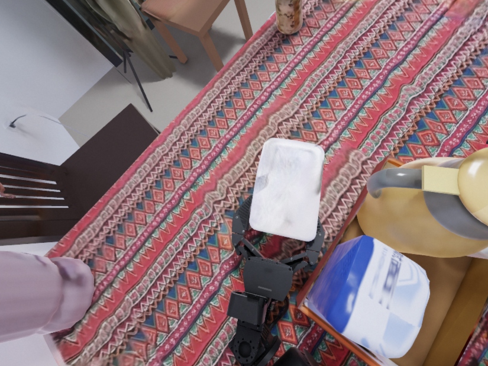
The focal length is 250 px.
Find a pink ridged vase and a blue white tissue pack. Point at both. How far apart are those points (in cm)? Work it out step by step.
Pink ridged vase: pixel (6, 288), depth ≈ 38.4 cm
Blue white tissue pack: pixel (367, 291), depth ≈ 26.5 cm
Gap across the image ≈ 51.0 cm
Depth gap = 38.4 − 26.5 = 11.9 cm
Distance = √(gap across the image² + depth gap²) = √(51.0² + 11.9²) = 52.4 cm
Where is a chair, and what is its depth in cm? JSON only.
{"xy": [189, 5], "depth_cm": 122.3}
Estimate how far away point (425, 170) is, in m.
0.237
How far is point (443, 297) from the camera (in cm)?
43.1
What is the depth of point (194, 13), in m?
1.198
